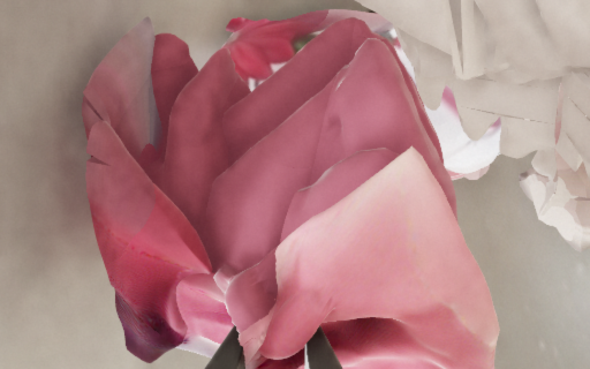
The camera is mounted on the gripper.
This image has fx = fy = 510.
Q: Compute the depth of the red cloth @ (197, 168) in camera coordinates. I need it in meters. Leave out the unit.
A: 0.147
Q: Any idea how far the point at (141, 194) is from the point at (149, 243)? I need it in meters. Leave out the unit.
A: 0.014
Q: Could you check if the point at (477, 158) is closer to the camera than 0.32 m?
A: yes
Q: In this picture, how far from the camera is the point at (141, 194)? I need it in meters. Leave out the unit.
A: 0.125
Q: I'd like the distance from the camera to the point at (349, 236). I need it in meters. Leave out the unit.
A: 0.104
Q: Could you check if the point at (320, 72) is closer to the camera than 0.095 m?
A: no
